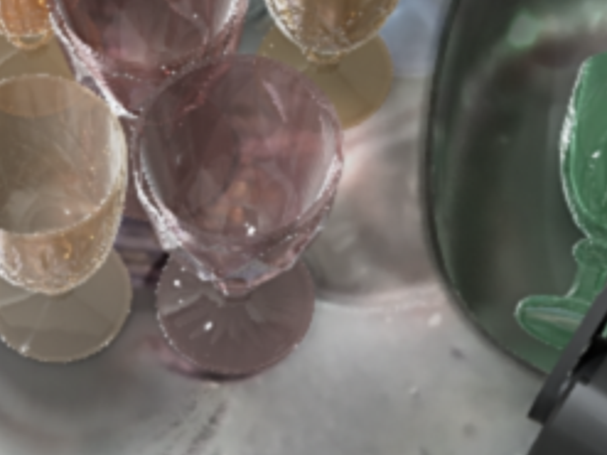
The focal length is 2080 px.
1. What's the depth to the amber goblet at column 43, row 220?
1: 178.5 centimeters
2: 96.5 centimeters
2: 96.5 centimeters
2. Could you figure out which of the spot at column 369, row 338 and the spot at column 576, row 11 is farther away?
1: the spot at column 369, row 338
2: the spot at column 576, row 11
2: the spot at column 576, row 11
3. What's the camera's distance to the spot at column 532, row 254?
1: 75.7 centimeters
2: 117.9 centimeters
2: 117.9 centimeters
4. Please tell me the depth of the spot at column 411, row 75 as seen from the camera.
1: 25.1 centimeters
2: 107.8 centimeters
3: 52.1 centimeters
2: 107.8 centimeters
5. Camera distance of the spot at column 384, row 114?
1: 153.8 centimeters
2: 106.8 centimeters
2: 106.8 centimeters
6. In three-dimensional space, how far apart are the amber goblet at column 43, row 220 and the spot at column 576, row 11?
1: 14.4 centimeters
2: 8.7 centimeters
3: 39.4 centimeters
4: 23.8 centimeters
3: 39.4 centimeters
